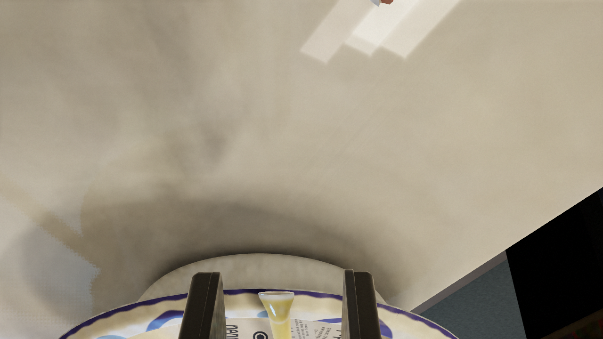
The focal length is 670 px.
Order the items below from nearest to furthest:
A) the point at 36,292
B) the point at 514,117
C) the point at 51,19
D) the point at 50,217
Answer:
the point at 51,19
the point at 514,117
the point at 50,217
the point at 36,292

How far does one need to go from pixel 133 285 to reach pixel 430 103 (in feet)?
0.433

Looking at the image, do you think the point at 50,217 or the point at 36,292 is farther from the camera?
the point at 36,292

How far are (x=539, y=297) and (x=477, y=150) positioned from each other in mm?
567

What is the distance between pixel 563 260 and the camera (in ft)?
2.259

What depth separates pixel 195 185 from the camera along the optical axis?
19.8 cm

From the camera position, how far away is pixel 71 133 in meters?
0.179

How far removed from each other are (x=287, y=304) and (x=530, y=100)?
3.22 inches

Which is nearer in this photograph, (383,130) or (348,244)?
(383,130)

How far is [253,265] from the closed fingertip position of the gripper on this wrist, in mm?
61

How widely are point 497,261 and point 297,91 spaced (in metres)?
1.833

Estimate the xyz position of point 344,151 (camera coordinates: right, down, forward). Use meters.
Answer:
(0.012, -0.005, 0.187)

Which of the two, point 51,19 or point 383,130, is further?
point 383,130

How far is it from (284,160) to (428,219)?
0.054 metres

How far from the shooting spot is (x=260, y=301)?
0.181m

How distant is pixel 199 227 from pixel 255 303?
0.141 feet

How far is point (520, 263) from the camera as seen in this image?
737 mm

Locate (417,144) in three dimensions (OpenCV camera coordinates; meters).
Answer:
(0.032, -0.007, 0.185)

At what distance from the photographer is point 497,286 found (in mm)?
2004

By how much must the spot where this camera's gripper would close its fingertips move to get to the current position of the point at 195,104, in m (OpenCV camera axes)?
(-0.023, -0.048, 0.016)

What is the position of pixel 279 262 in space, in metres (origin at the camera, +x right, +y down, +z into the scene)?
(-0.007, 0.030, 0.218)

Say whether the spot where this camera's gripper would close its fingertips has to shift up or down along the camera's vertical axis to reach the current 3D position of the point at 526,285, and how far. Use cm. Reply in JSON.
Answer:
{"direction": "down", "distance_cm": 9.4}

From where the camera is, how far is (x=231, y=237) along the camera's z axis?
0.721 ft

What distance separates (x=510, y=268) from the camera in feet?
2.455

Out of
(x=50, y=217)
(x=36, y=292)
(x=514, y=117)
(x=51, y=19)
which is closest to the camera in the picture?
(x=51, y=19)

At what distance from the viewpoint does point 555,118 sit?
177mm

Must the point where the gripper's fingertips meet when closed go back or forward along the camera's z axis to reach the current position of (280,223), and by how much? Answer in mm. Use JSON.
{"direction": "forward", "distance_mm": 58}
